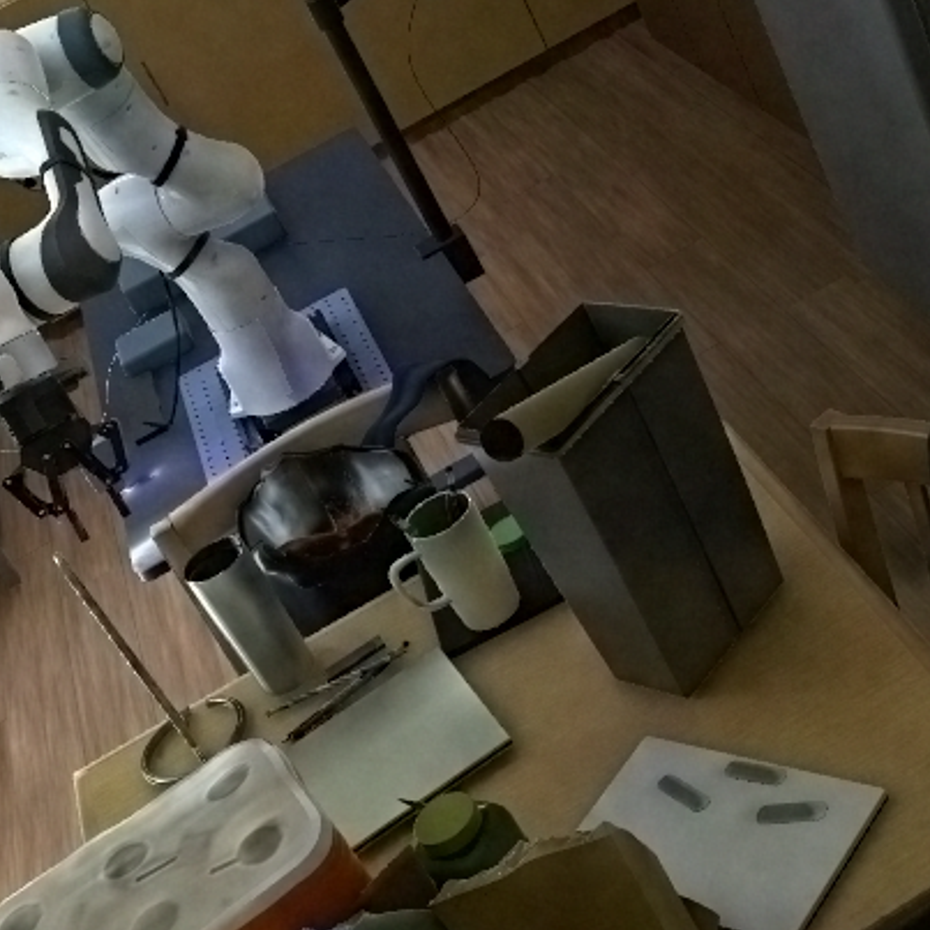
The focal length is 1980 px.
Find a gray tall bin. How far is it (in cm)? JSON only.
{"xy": [594, 511], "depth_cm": 192.8}
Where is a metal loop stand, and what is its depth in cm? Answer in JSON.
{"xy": [183, 728], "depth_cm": 231.6}
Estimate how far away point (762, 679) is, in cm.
204.7
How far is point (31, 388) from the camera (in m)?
2.10
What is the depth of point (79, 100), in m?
2.54
